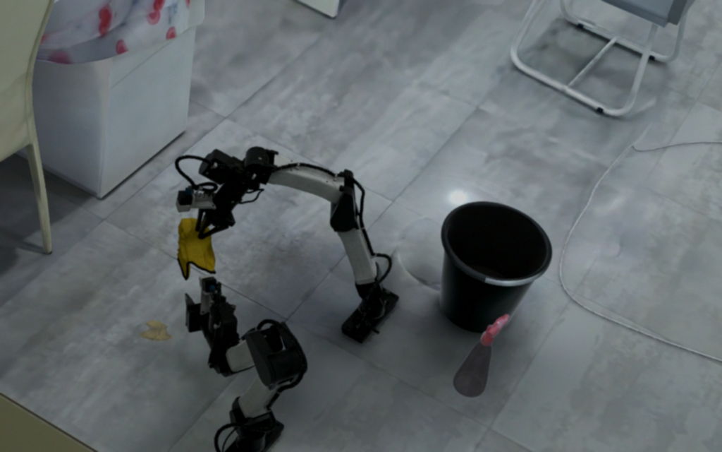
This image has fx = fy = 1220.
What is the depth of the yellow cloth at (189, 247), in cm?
299.8
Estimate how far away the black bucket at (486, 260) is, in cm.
319.5
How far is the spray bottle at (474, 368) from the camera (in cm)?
305.0
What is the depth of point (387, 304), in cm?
328.8
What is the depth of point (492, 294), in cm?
316.0
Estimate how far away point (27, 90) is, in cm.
288.5
